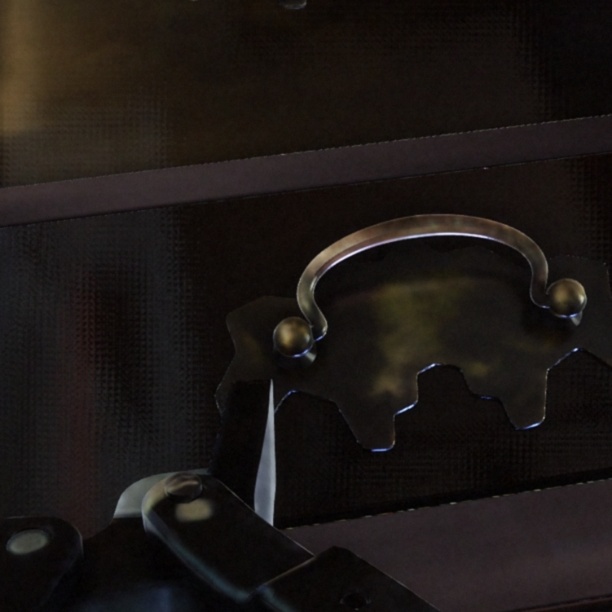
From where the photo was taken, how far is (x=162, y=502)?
0.358 ft

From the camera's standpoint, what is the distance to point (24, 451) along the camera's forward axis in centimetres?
19.4

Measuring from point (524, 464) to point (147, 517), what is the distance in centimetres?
10.5

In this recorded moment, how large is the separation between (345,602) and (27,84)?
0.213 meters

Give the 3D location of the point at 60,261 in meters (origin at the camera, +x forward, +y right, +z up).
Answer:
(0.220, -0.059, 0.011)

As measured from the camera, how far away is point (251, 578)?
97mm

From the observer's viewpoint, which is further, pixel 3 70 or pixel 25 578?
pixel 3 70

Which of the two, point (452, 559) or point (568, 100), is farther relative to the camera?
point (568, 100)

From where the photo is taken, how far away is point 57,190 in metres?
0.232

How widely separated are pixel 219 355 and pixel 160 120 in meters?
0.081

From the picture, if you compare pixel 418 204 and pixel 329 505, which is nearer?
pixel 329 505

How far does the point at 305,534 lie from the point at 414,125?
0.121 metres

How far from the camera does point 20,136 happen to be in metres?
0.251

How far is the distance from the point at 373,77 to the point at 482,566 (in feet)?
0.471

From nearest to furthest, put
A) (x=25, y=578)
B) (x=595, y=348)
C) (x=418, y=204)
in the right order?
(x=25, y=578), (x=595, y=348), (x=418, y=204)

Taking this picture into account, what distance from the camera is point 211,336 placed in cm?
20.8

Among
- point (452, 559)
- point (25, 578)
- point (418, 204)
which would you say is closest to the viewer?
point (25, 578)

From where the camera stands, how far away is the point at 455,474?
0.189 meters

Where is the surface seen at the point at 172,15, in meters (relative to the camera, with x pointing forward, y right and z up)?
(0.275, -0.040, 0.087)

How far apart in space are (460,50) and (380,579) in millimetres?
206

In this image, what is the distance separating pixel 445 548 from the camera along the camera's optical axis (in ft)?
0.593

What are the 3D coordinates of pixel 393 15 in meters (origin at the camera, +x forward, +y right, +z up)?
(0.273, 0.026, 0.087)

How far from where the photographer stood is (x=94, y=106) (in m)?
0.256
